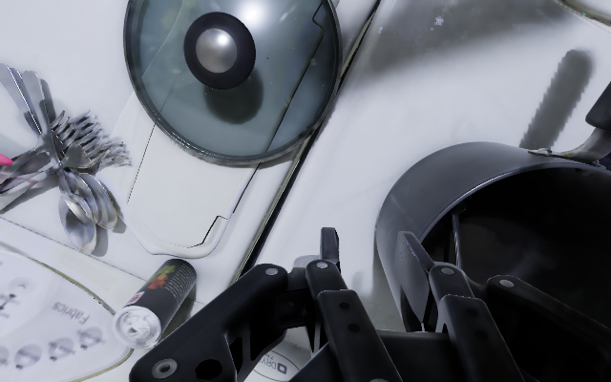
the spot at pixel (119, 173) depth	0.323 m
depth to the spot at pixel (103, 102)	0.308 m
depth of the spot at pixel (436, 205)	0.224 m
